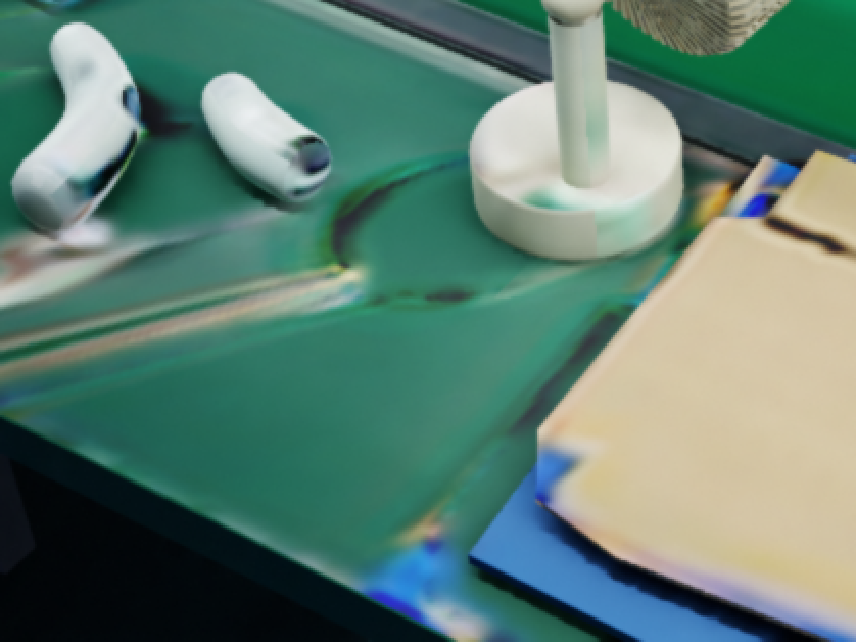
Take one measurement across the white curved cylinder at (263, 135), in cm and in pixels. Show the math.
True size: about 3.9 cm
Edges: (236, 169), (283, 112)
Size in the image = sqrt((283 - 236)^2 + (169 - 112)^2) = 74 px
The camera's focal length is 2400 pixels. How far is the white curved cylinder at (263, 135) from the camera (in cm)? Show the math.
Distance from the camera = focal length * true size / size in the image = 2400 * 3.9 / 74 = 126.5 cm
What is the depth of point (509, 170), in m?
1.210
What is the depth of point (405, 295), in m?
1.198
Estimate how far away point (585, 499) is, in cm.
105.3
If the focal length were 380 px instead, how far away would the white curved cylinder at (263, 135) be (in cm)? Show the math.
Distance from the camera = focal length * true size / size in the image = 380 * 3.9 / 74 = 20.0 cm
